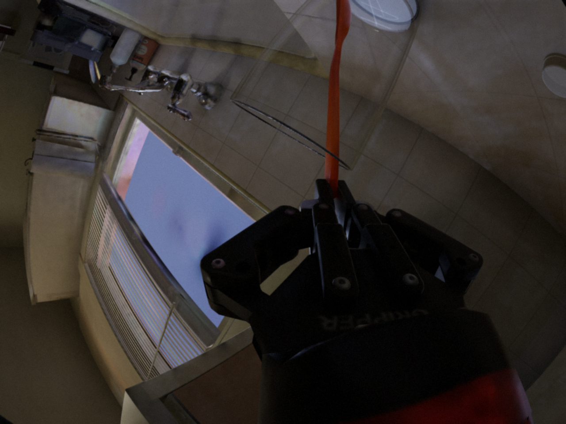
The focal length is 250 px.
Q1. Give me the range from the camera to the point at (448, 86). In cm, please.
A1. about 17.6 cm

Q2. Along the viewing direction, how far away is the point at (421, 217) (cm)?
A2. about 31.3 cm

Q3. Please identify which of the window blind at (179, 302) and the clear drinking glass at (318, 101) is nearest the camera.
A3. the clear drinking glass

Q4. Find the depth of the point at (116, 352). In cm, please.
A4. about 80.7 cm

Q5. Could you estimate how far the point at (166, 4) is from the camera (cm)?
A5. about 55.8 cm

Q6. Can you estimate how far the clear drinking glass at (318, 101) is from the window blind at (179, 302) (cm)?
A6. about 61.6 cm

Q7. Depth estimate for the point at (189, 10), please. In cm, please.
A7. about 53.7 cm

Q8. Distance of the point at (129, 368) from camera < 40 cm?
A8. no

